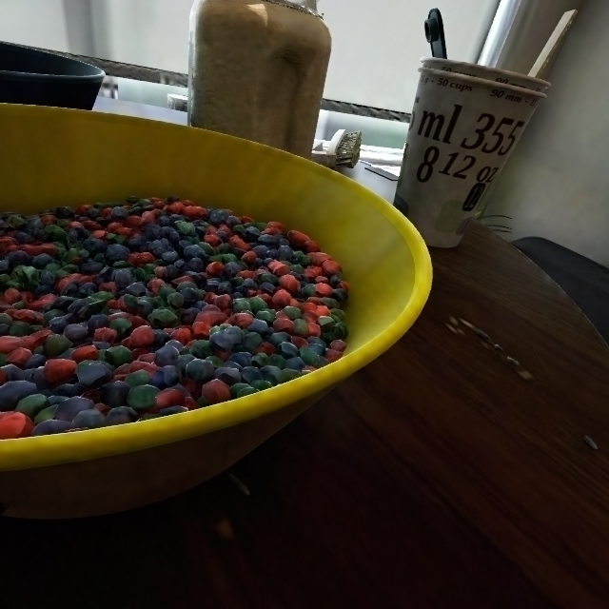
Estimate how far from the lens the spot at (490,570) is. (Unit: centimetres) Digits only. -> 10.2
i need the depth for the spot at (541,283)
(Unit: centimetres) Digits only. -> 28.1
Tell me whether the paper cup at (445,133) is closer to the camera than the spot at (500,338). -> no
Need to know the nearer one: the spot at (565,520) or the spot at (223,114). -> spot at (565,520)
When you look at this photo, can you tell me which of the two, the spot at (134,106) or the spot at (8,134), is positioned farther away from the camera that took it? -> spot at (134,106)
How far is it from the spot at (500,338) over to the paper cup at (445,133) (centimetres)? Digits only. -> 14.2
